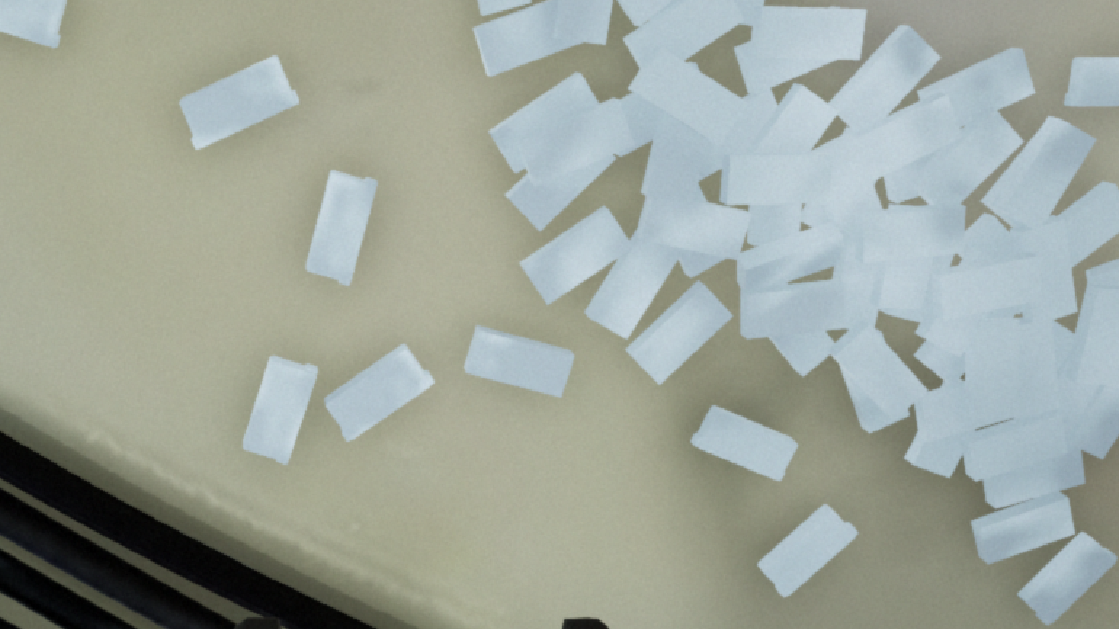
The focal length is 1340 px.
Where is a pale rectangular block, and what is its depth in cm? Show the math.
Location: (885, 66)
Endpoints: (845, 121), (922, 38)
Apparent span = sqrt((922 - 845)^2 + (121 - 38)^2) = 113 px
Real span: about 1.4 cm
Distance = focal length * real span / apparent span = 1340 * 1.4 / 113 = 16.6 cm
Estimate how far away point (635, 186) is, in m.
0.180
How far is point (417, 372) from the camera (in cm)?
18.1
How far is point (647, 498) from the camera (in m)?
0.194
